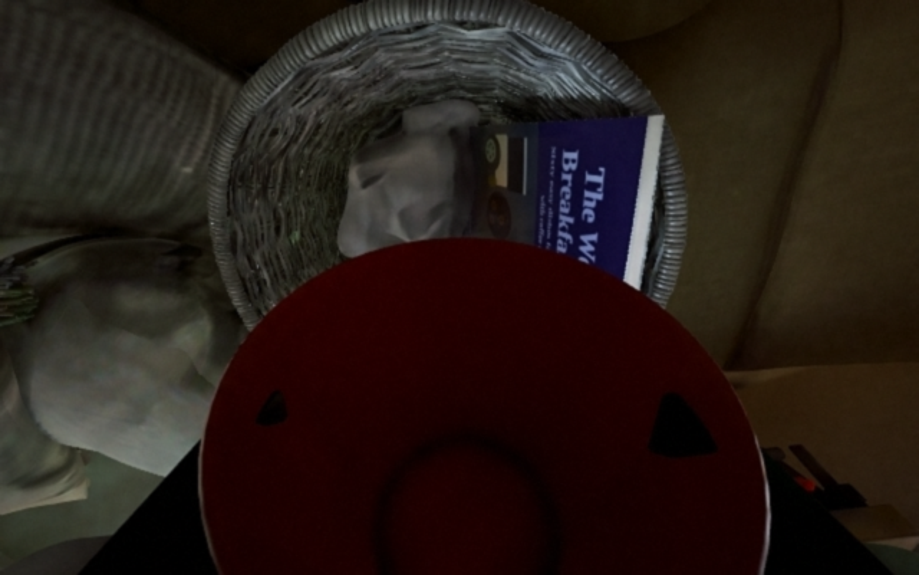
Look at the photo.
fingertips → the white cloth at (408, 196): 248 millimeters.
